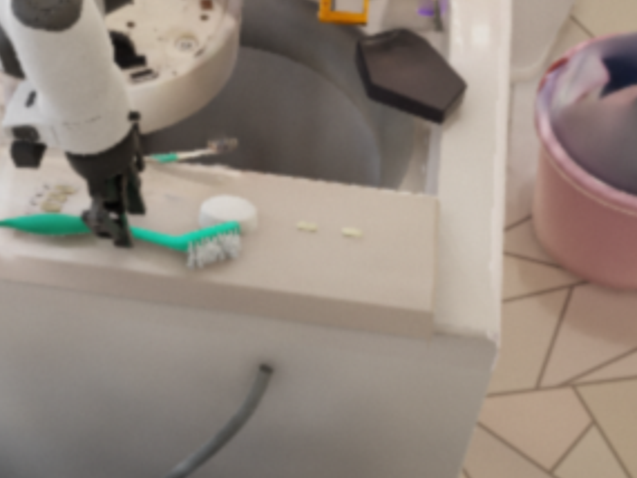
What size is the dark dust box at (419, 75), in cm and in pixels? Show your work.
Actual size ≈ 13.8 cm
Endpoints: (355, 52), (464, 92)
Size in the image = √((464 - 355)² + (92 - 52)²) = 116 px
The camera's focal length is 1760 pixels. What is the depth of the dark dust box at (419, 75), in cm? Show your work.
Distance from the camera = focal length · actual size / size in the image = 1760 · 13.8 / 116 = 209.4 cm
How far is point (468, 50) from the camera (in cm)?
217.9
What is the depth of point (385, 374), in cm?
196.2
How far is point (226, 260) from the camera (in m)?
1.896
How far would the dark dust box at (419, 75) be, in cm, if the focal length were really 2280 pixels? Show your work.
Distance from the camera = focal length · actual size / size in the image = 2280 · 13.8 / 116 = 271.2 cm
